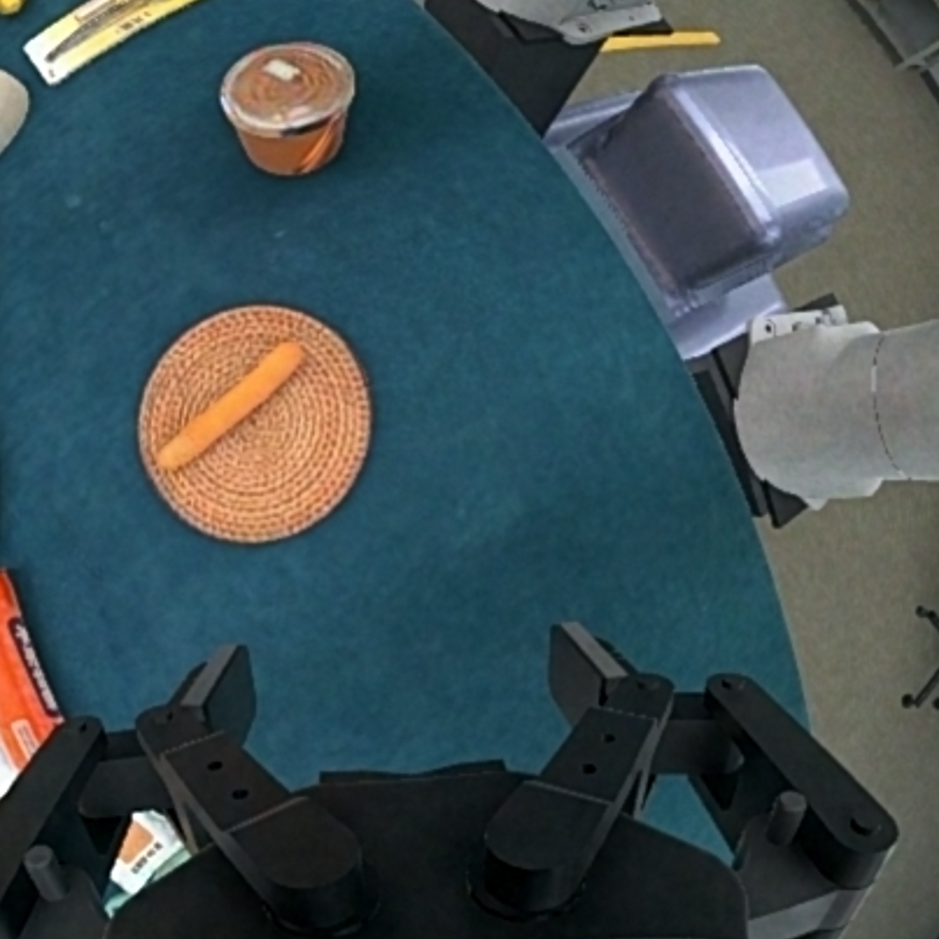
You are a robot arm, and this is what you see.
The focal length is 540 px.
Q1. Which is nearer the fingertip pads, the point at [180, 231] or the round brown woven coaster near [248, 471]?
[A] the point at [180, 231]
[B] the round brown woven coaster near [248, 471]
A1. [B]

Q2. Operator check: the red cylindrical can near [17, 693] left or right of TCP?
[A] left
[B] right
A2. [A]

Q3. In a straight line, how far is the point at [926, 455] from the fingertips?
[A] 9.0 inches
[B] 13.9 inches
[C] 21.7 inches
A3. [B]

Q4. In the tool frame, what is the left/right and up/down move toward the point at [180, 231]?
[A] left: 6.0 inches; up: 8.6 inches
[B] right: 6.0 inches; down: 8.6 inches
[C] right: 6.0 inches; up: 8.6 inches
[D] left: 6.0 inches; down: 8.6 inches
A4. [A]

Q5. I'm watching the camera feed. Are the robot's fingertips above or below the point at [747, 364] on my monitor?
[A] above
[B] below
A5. [B]

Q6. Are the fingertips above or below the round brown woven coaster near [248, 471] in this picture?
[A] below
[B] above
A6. [A]

